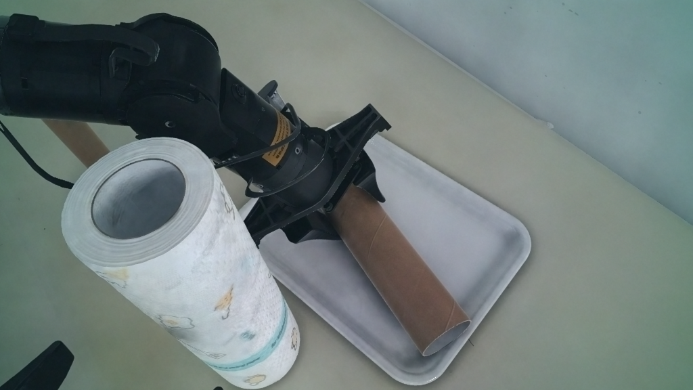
How far away from the viewer does point x=60, y=68 sit? No need to be exact. Spell it out.
Twenty-seven centimetres.
Tell me the distance from the viewpoint to the brown empty cardboard tube located at x=409, y=284. No need to be exact. Spell it out.
Forty-one centimetres.
Which is the more distant of point x=336, y=133 and the white paper towel roll located at x=181, y=247?
Point x=336, y=133.
